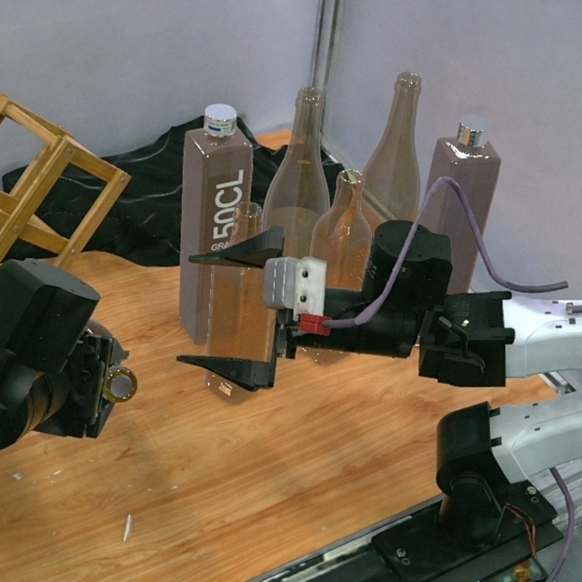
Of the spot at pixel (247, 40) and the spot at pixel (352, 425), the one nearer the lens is the spot at pixel (352, 425).
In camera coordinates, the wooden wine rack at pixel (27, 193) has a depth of 1.22 meters.
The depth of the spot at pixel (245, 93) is 1.69 meters.
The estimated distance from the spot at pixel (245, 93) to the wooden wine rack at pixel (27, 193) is 0.55 meters.
